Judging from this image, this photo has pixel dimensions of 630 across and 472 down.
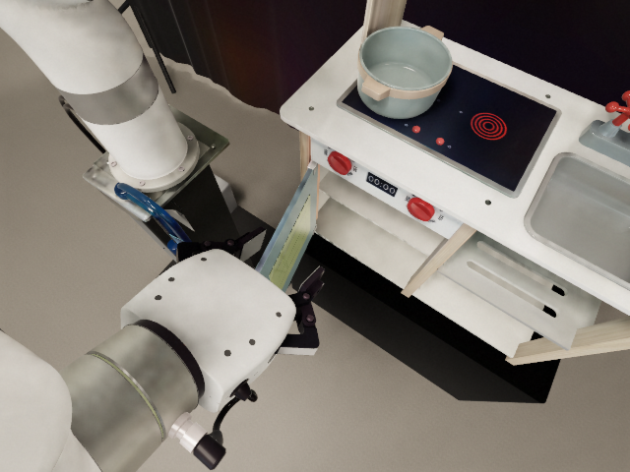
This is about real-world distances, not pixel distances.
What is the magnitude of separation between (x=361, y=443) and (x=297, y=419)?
20.0cm

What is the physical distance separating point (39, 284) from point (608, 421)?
74.75 inches

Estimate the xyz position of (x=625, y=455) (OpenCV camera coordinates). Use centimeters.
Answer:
(90.9, 64.4, 100.4)

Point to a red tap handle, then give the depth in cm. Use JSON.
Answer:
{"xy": [610, 106], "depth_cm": 41.7}

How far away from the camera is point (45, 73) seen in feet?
1.06

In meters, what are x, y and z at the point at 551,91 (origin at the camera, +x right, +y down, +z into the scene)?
(0.354, -0.216, 0.512)

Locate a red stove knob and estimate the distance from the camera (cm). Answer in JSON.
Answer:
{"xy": [344, 167], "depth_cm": 50.3}

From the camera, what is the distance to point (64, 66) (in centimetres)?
30.9

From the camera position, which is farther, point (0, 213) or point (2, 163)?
point (2, 163)

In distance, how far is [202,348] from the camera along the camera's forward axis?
0.23 m

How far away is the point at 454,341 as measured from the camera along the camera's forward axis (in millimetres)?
718

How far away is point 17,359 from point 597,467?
55.60 inches

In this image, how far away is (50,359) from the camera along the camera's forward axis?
1.09 meters

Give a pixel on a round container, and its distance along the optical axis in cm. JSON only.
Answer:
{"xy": [392, 66], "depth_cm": 52.1}

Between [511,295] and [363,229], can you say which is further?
[363,229]

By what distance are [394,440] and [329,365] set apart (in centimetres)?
28.0

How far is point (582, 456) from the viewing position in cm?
100.1

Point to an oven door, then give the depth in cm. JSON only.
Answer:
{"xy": [303, 201], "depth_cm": 57.2}

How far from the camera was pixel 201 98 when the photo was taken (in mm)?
1574

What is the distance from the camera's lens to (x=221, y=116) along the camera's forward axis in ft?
5.02

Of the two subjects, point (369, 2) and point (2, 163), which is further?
point (2, 163)
